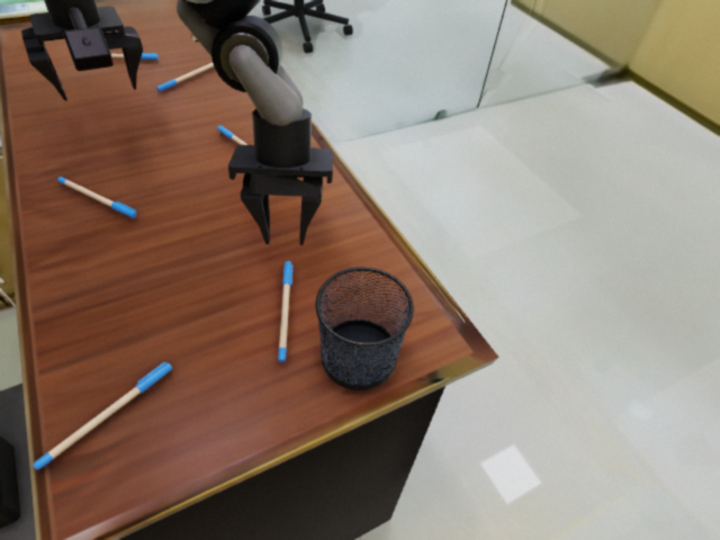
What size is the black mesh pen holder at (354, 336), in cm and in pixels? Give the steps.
Actual size ≈ 12.6 cm
Edge pixels: (337, 384), (377, 268)
Apparent size = √((377 - 337)² + (384 - 268)²) = 123 px
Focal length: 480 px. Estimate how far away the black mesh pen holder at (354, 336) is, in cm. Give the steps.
Distance = focal length · actual size / apparent size = 480 · 12.6 / 123 = 49.2 cm
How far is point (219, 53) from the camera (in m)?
0.416
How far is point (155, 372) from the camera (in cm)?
49.3
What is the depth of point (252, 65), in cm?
41.1
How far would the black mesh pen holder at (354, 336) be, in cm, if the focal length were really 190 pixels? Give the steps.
Distance = focal length · actual size / apparent size = 190 · 12.6 / 123 = 19.5 cm
